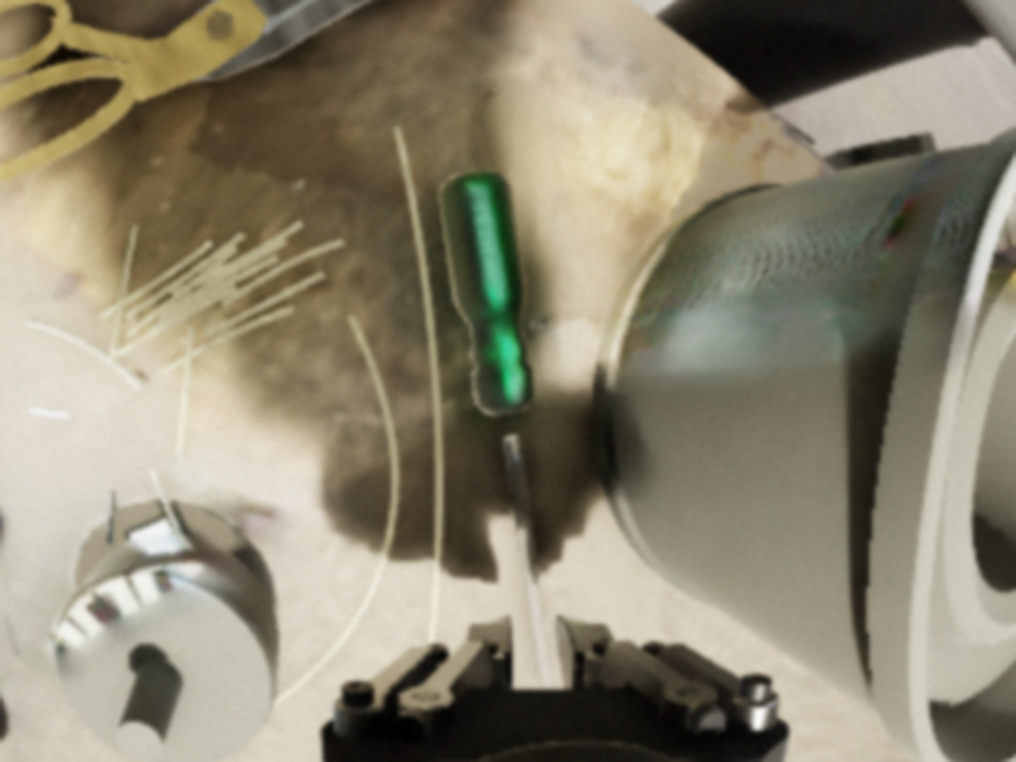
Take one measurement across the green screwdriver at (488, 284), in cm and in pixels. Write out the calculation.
True size ≈ 8.5 cm
Opposite edges: (472, 170), (507, 413)
Apparent size = √((507 − 472)² + (413 − 170)²) = 246 px
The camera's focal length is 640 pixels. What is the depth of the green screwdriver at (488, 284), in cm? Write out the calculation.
Distance = focal length × true size / apparent size = 640 × 8.5 / 246 = 22.1 cm
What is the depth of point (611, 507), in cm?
26.2
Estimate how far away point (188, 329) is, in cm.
19.9
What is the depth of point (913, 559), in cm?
10.6
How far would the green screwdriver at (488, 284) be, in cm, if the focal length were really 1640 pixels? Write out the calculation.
Distance = focal length × true size / apparent size = 1640 × 8.5 / 246 = 56.7 cm
